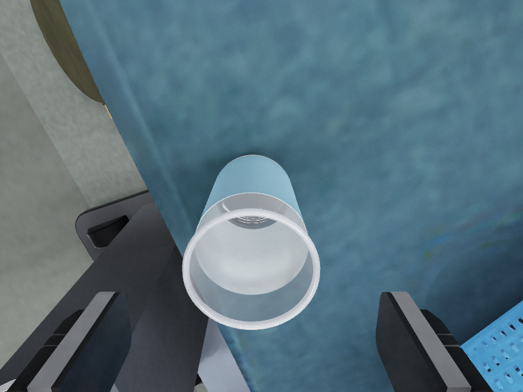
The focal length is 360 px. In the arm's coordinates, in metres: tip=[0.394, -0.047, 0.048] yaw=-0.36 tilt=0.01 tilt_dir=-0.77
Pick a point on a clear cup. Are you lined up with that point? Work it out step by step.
Clear cup: at (249, 286)
Spot straight below the gripper: (256, 189)
Gap right in the image ~ -0.003 m
Gap up in the image ~ -0.026 m
Image right, in the arm's axes = (cos(yaw), sin(yaw)) = (cos(-0.36), sin(-0.36)) = (0.936, -0.352)
Image up, in the arm's axes = (-sin(yaw), cos(yaw)) = (0.352, 0.936)
Move = gap right * image right + gap up * image up = -0.003 * (0.936, -0.352) + (-0.026) * (0.352, 0.936) = (-0.012, -0.023) m
Goal = tip + move = (0.394, -0.047) + (-0.012, -0.023) = (0.382, -0.070) m
Distance to move = sqrt((-0.012)**2 + (-0.023)**2) = 0.026 m
Lined up (within 0.02 m)? 0.026 >= 0.02, so no
